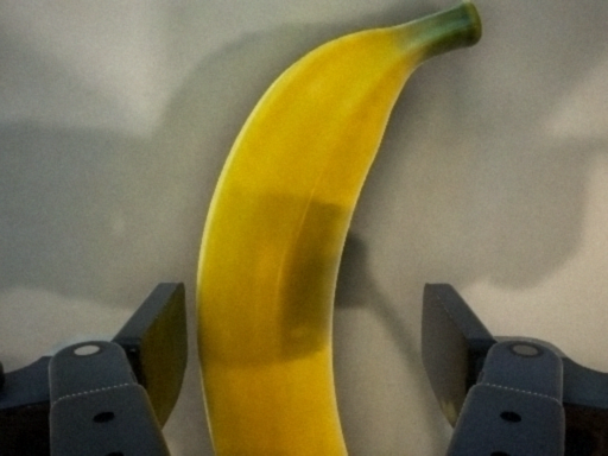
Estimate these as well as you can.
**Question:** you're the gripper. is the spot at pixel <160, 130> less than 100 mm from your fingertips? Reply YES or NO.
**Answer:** YES

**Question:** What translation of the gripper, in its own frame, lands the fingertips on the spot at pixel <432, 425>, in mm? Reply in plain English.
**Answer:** It's 40 mm to the right, 44 mm down and 18 mm forward in the gripper's frame.

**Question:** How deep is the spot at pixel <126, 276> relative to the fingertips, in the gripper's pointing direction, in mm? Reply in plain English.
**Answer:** Around 18 mm to go.

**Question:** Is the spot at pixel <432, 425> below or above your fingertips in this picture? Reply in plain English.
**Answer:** The spot at pixel <432, 425> appears below the fingertips in the picture.

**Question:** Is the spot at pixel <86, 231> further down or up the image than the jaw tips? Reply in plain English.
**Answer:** In the image, the spot at pixel <86, 231> appears further up.

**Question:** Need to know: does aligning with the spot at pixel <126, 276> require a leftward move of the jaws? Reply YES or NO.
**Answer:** YES

